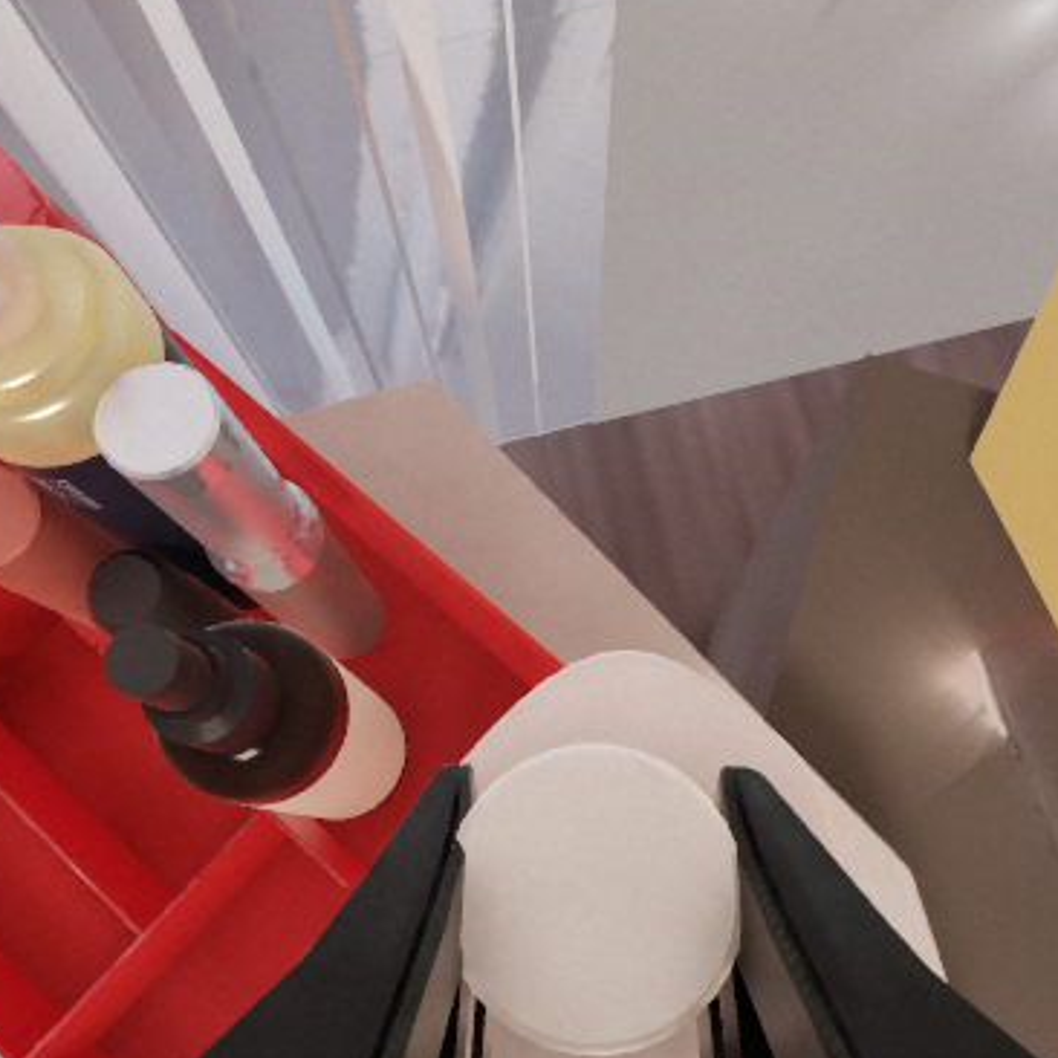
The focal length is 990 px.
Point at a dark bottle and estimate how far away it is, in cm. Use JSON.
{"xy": [302, 755], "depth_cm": 21.6}
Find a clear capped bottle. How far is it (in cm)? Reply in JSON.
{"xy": [316, 599], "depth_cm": 26.5}
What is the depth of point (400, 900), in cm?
7.4
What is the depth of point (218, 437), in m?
0.185
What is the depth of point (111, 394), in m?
0.186
